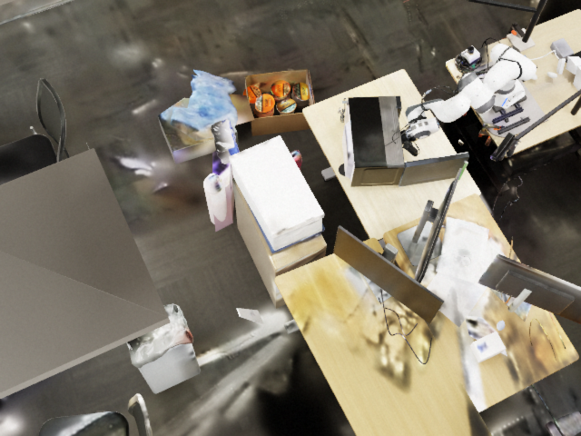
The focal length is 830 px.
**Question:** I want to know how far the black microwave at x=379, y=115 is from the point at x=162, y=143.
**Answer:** 1.65 meters

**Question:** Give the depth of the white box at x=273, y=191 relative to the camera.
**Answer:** 4.26 meters

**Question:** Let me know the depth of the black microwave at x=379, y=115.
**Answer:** 4.54 meters

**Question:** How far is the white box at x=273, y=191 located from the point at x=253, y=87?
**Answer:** 1.51 meters

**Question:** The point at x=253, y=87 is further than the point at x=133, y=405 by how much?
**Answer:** 1.59 meters

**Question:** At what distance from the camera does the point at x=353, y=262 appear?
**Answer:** 4.20 meters

